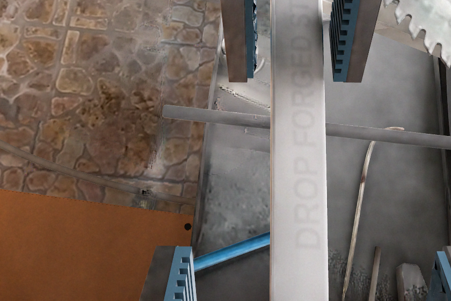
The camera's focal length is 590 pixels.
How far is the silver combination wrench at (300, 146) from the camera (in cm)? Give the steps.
True span ≈ 1.7 cm
Edges: (270, 146), (325, 146)
Apparent span = 325 - 270 = 55 px
Distance from the camera = focal length * true span / apparent span = 590 * 1.7 / 55 = 18.2 cm
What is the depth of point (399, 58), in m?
0.613
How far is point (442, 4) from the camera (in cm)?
30.3
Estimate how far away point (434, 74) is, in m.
0.612
